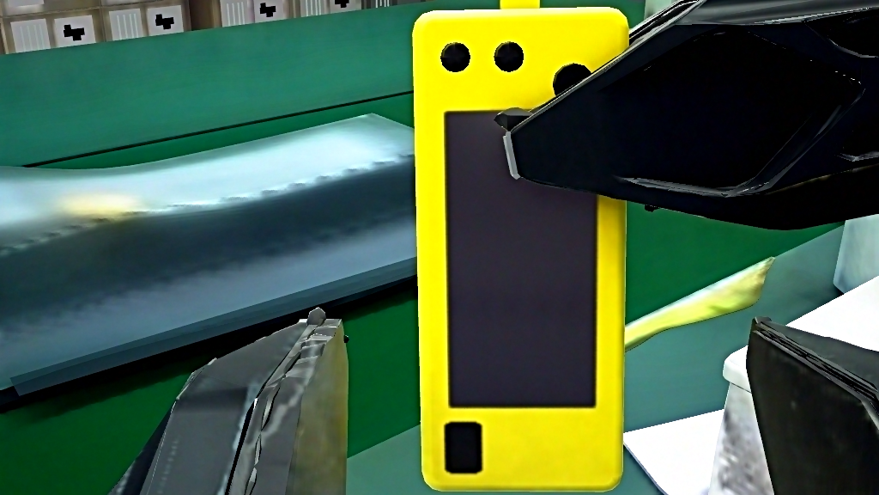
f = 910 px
Expressed in the hand's own frame, the displacement to pixel (469, 60) is 8 millimeters left, 26 millimeters up and 19 millimeters forward.
With the gripper as reference, pixel (65, 257) sits to the left.
Pixel (135, 284) sits 369 millimeters from the gripper's fingertips.
